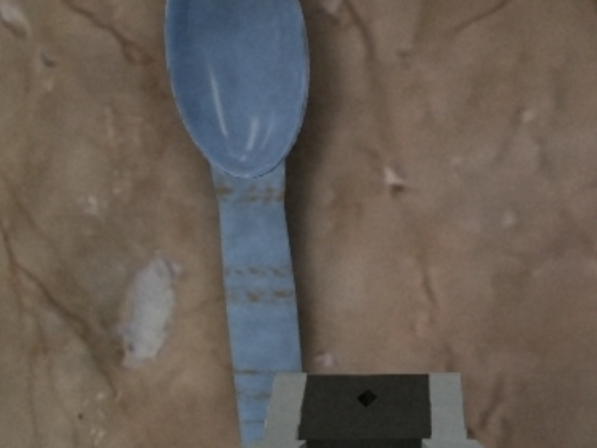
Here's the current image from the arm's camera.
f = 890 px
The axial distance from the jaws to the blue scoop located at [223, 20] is 105mm.
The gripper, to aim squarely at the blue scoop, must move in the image up.
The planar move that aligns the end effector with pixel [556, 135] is 44mm right and 4mm up.
